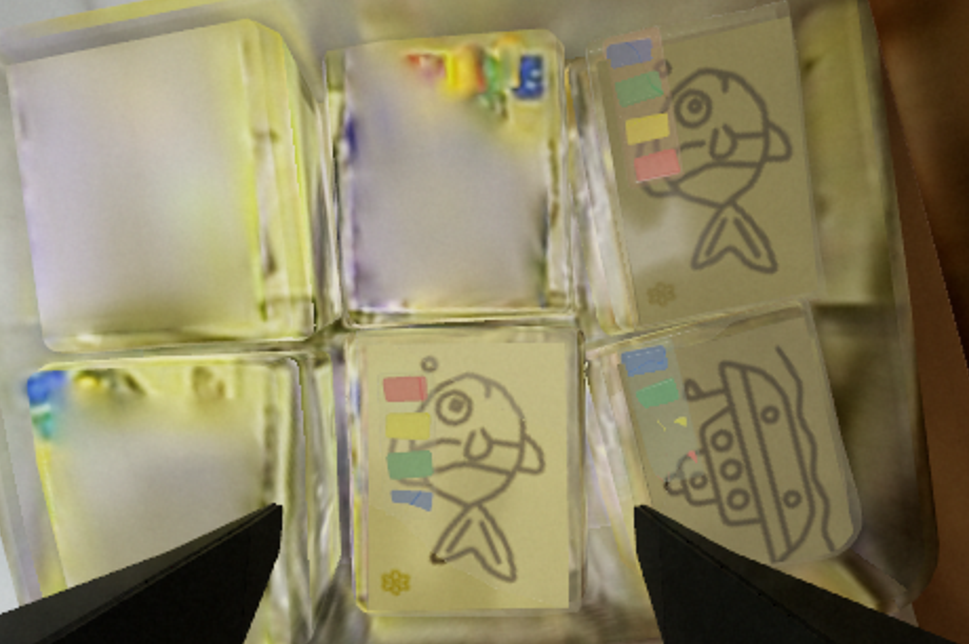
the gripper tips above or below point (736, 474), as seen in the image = below
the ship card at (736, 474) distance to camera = 0.172 m
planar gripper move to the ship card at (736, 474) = right: 0.117 m / up: 0.003 m
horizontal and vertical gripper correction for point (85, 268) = left: 0.151 m / up: 0.088 m
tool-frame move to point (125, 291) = left: 0.135 m / up: 0.079 m / forward: 0.051 m
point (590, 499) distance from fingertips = 0.142 m
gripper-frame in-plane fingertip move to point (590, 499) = right: 0.066 m / down: 0.022 m
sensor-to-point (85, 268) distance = 0.157 m
